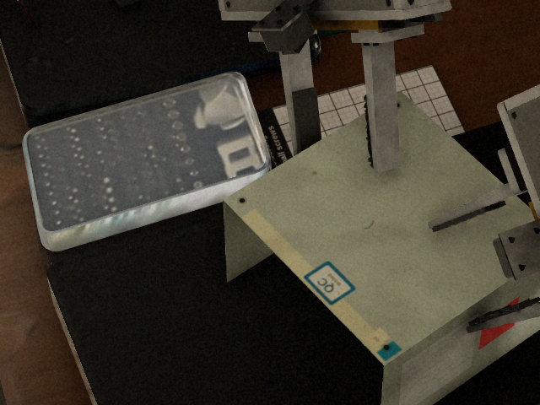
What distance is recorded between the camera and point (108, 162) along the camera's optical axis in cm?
125.9

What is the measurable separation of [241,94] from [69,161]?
132mm

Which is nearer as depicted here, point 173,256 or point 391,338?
point 391,338

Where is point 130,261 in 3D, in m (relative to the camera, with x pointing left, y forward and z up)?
(0.093, 1.212, -0.040)

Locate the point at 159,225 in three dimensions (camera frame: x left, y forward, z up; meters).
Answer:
(0.077, 1.258, -0.016)

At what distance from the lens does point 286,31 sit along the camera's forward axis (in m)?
1.088

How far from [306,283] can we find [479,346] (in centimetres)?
12.1

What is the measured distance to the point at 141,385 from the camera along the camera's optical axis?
1.152m

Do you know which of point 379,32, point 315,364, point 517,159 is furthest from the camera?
point 315,364

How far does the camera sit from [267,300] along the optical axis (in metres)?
1.192

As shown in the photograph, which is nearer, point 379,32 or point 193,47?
point 379,32

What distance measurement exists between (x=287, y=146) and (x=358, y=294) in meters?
0.265

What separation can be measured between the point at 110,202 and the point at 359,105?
0.220 metres

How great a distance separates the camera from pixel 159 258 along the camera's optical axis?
1.214 meters

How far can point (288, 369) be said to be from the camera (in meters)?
1.158

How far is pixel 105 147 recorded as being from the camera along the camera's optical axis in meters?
1.267

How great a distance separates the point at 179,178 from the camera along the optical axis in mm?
1248

